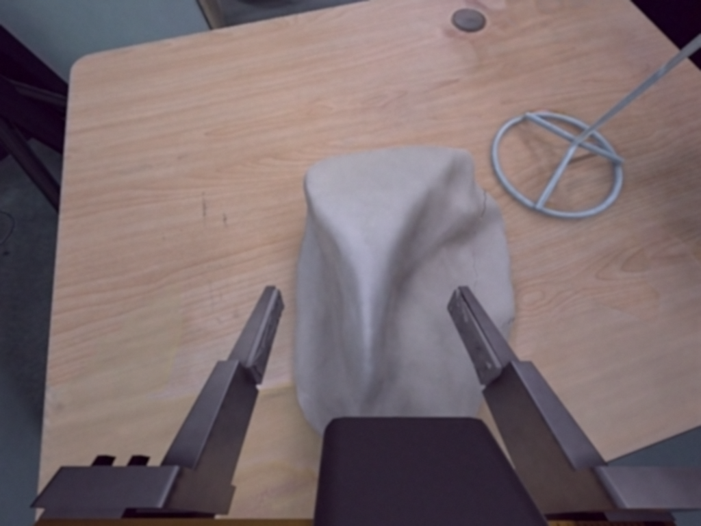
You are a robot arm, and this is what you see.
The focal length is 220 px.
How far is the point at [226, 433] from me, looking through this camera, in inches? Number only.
2.5

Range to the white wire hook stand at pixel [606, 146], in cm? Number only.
24.6

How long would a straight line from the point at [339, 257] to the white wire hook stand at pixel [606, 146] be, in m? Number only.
0.353

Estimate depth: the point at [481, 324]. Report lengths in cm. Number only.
8.8

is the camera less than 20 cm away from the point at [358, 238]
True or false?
true

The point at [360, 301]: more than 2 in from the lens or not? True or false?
true

